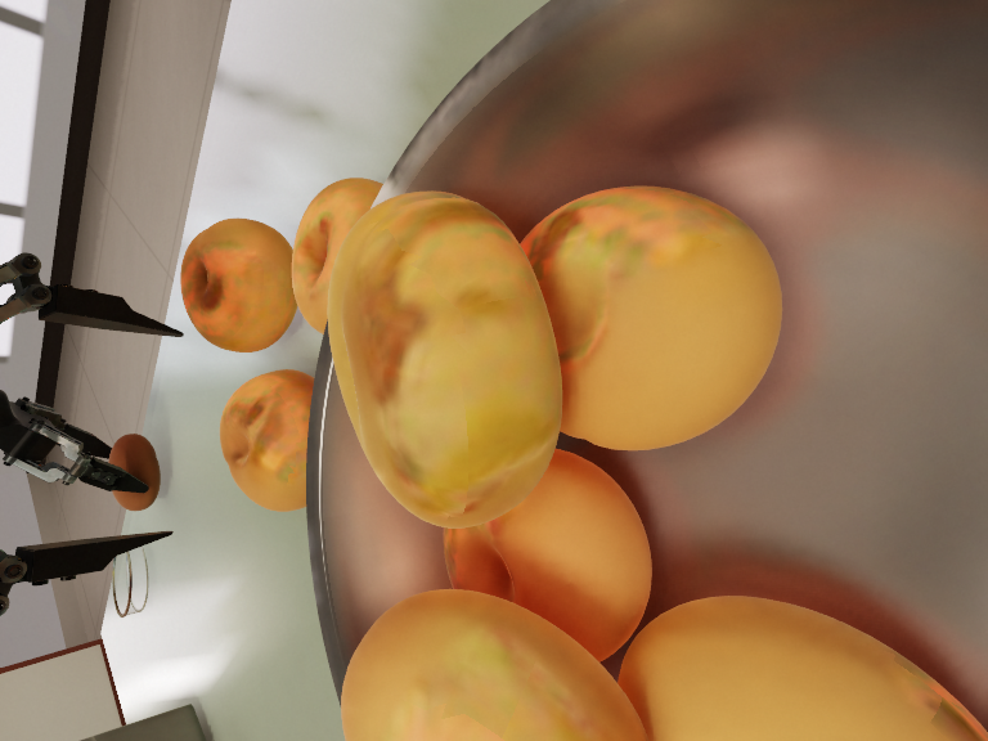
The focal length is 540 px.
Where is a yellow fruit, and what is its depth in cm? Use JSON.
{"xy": [421, 338], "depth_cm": 12.3}
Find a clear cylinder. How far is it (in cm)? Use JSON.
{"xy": [124, 588], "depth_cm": 62.6}
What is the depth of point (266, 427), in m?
0.302
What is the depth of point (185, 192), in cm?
162.5
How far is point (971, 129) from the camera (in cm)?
12.1
